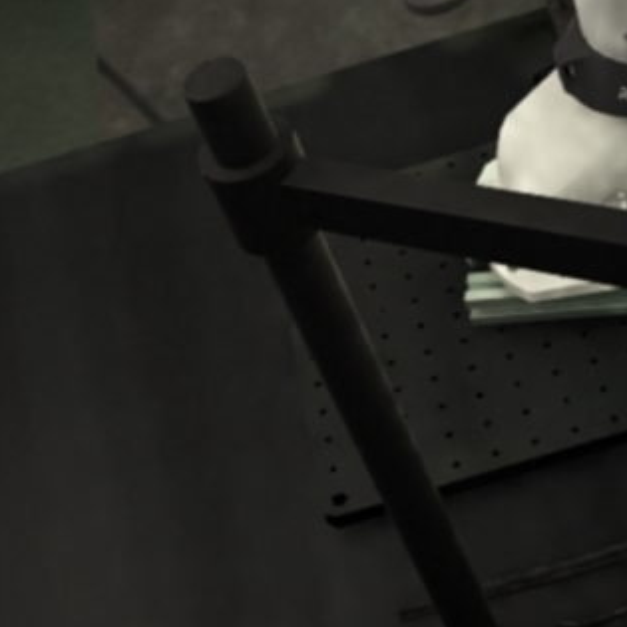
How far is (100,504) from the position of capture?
114.4cm

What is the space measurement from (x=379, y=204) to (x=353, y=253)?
0.55m

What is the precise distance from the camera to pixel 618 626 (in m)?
0.97

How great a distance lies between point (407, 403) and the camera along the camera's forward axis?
111.3 centimetres

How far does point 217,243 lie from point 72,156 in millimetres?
194

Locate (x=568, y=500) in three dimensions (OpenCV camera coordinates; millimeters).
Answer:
(154, 114, 1038)

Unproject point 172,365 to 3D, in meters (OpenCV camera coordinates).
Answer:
(-0.099, 0.036, 1.217)

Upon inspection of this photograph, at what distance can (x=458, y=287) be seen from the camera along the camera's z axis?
117.3 centimetres

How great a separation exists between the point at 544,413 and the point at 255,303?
0.843 ft

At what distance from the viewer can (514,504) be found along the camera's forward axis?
3.437 feet

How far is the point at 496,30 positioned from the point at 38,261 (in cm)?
40.7

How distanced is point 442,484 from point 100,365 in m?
0.30

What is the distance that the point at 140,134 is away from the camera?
1.42 metres

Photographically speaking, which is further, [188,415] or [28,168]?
[28,168]

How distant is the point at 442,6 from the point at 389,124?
0.15 metres

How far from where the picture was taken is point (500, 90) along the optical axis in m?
1.33

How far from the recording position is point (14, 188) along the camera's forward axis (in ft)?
4.63

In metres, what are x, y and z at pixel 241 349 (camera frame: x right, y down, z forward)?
(-0.050, 0.025, 1.209)

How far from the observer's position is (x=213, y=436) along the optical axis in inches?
45.58
